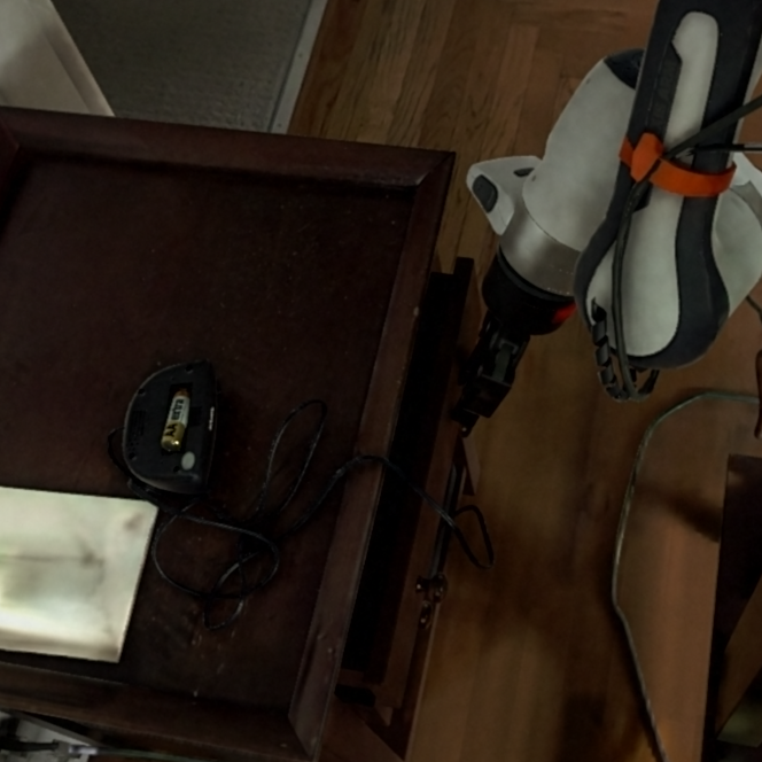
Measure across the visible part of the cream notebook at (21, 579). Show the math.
Real size ≈ 12.2 cm
Edge pixels: (14, 650), (32, 490)
Size in pixels = √((32 − 14)² + (650 − 490)²) = 161 px
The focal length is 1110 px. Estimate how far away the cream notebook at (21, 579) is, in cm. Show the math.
Distance from the camera = focal length × real size ÷ size in pixels = 1110 × 12.2 ÷ 161 = 84.1 cm
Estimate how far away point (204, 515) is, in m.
0.84
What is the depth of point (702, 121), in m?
0.61
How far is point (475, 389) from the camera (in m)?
0.87
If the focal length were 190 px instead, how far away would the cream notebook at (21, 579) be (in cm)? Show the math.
Distance from the camera = focal length × real size ÷ size in pixels = 190 × 12.2 ÷ 161 = 14.4 cm
